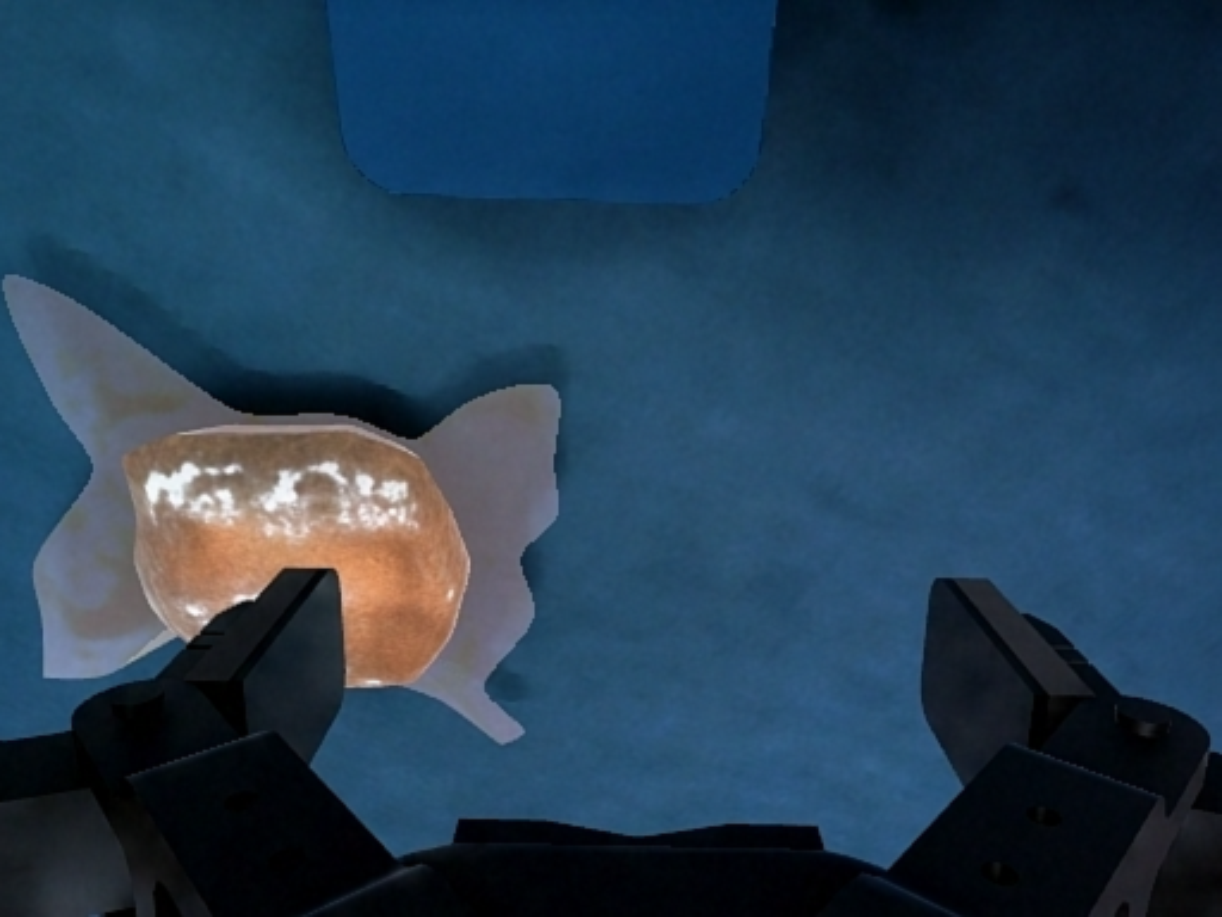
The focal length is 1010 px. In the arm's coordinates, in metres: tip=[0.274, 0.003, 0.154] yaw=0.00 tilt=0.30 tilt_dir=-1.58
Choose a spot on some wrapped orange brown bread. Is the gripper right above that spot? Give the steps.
Wrapped orange brown bread: pixel (180, 528)
Where the gripper would land: (634, 363)
Offset right in the picture ≈ -0.098 m
Offset up in the picture ≈ -0.029 m
Picture right, in the arm's axes = (cos(yaw), sin(yaw)) = (cos(0.00), sin(0.00)) = (1.000, 0.000)
Picture up, in the arm's axes = (-sin(yaw), cos(yaw)) = (0.000, 1.000)
Move = offset right * picture right + offset up * picture up = -0.098 * (1.000, 0.000) + (-0.029) * (0.000, 1.000) = (-0.098, -0.029) m
Target = tip + move = (0.274, 0.003) + (-0.098, -0.029) = (0.176, -0.026) m
Distance to move = sqrt((-0.098)^2 + (-0.029)^2) = 0.102 m
Lined up (within 0.02 m)? 0.102 >= 0.02, so no
